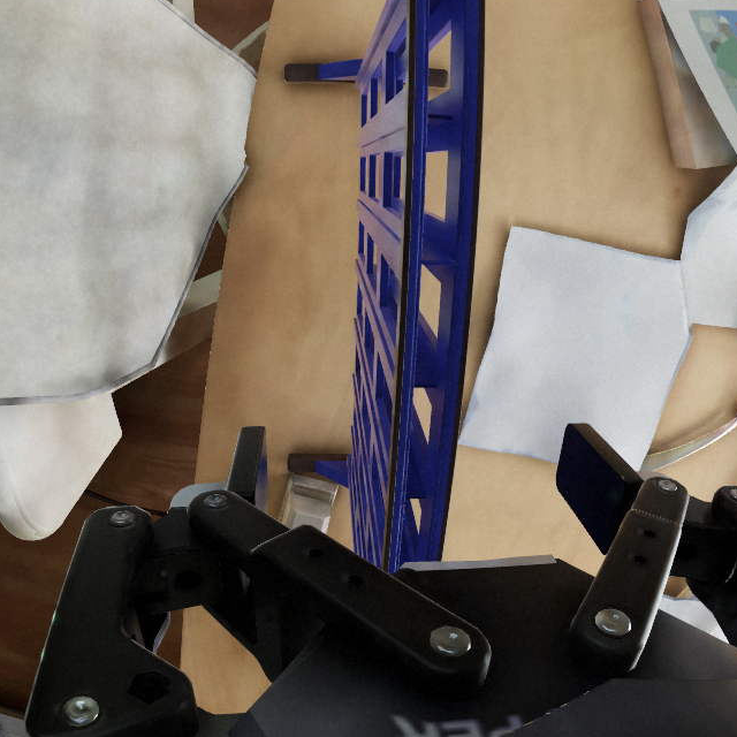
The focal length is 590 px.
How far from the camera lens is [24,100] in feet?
0.606

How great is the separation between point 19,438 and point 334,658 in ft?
0.737

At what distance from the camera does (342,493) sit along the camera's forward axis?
0.435 m

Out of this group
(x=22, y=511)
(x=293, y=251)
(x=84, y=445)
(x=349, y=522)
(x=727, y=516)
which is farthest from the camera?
(x=349, y=522)

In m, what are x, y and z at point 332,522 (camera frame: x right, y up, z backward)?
(-0.028, -0.119, -0.444)

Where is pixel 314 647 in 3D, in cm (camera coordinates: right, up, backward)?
(-0.8, -4.1, -8.0)

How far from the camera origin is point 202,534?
0.106 metres

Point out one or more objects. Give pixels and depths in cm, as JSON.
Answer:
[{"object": "napkin", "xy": [559, 352], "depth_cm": 40.4}, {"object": "white cloth", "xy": [70, 264], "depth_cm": 22.8}]

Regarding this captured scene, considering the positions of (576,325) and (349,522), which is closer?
(576,325)

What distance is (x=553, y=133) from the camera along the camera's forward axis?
35.7 cm

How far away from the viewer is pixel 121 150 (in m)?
0.241

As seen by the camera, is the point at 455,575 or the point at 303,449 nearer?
the point at 455,575

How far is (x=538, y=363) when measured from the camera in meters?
0.406

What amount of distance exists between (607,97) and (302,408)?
0.996 feet

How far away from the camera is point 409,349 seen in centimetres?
14.0

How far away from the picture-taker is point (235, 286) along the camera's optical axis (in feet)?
1.236

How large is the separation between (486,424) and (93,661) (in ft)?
1.219

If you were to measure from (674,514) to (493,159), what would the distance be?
300 millimetres
